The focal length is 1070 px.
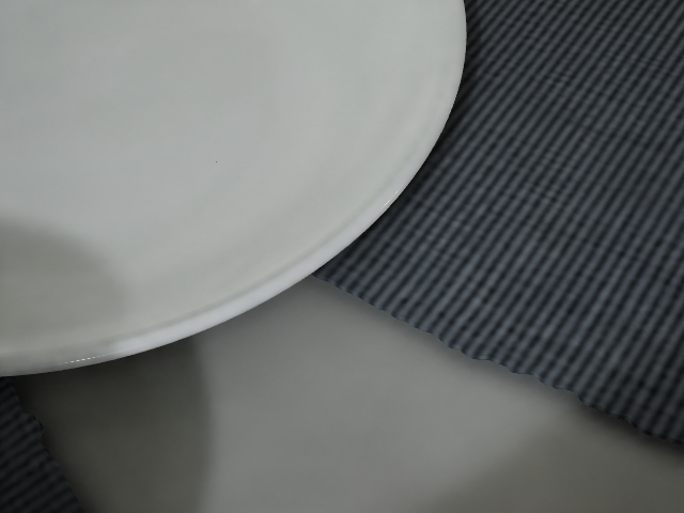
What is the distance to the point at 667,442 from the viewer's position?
0.208m

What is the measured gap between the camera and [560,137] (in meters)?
0.262

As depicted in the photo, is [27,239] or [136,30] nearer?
[27,239]

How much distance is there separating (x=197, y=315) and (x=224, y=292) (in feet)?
0.037

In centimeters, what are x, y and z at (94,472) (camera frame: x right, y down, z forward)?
(-5.1, 4.5, 22.0)

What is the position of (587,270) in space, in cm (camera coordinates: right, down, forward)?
(5.4, 0.3, 23.5)

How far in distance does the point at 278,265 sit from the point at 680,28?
135 millimetres

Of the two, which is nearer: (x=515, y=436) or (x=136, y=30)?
(x=515, y=436)

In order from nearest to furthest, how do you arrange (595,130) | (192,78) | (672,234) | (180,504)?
(180,504) → (672,234) → (595,130) → (192,78)

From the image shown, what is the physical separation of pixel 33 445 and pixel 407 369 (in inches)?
3.13

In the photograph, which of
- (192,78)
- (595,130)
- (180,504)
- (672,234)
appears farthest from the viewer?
(192,78)

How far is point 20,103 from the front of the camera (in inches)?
11.33

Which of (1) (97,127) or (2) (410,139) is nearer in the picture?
(2) (410,139)

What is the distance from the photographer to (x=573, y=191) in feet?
0.821

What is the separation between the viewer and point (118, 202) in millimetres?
259

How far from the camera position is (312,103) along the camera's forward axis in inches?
10.69

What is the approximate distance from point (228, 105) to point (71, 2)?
71mm

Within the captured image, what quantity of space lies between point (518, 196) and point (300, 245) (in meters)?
0.057

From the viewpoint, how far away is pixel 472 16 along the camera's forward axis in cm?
29.7

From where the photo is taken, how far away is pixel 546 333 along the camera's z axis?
225 mm

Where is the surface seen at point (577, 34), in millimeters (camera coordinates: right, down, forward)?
(63, -59, 286)

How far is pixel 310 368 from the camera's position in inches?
9.07
